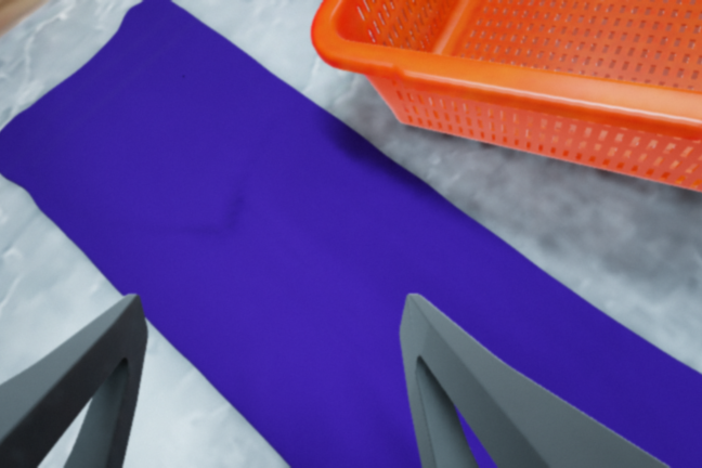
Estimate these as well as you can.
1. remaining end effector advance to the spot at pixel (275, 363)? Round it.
5 inches
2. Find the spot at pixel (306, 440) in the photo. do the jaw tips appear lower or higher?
higher
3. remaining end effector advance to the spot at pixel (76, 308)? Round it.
7 inches
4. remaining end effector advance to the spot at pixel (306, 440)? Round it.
3 inches
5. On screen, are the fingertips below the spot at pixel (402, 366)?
no
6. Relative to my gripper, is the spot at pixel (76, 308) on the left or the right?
left
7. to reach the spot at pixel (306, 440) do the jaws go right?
yes
